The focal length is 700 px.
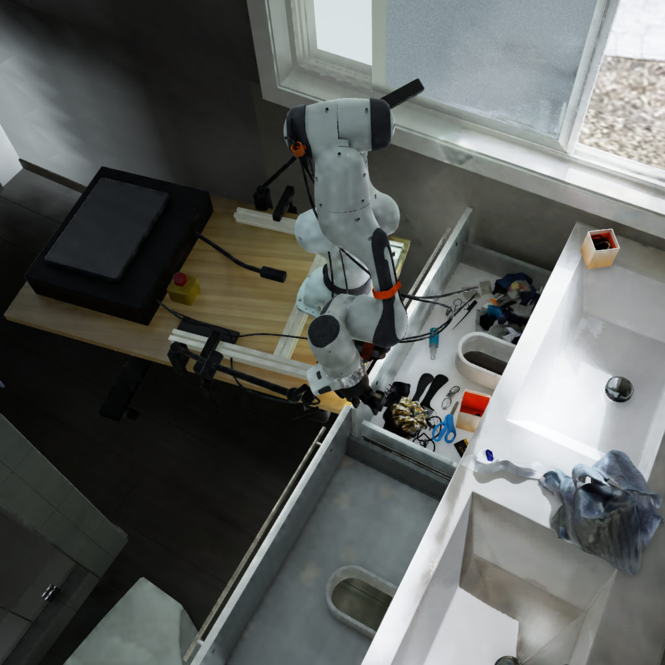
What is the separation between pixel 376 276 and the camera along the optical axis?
1411 millimetres

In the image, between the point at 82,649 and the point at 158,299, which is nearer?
the point at 158,299

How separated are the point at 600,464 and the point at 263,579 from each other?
802 mm

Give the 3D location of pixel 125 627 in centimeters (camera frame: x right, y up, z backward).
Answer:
(-66.8, -94.8, -226.9)

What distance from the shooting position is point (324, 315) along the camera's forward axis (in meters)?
1.451

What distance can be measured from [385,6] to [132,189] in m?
0.918

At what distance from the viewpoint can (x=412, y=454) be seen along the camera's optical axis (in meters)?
1.848

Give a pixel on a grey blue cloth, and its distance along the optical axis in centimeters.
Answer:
(632, 509), 136.8 centimeters

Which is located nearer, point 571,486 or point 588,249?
point 571,486

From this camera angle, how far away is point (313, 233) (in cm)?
163.9

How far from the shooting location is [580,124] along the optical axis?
1.795m

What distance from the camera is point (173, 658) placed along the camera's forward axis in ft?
7.252

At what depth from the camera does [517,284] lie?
2086 mm

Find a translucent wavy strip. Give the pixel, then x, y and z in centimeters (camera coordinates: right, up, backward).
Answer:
(478, 464), at (32.8, -29.4, -157.7)

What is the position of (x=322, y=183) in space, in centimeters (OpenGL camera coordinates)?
(-1.9, 28.4, -134.2)

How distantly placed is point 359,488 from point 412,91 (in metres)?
1.054

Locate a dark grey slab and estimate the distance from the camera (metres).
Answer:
[123,206], 2.123 metres

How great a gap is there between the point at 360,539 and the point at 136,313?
2.852 ft

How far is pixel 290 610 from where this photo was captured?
168.7 centimetres
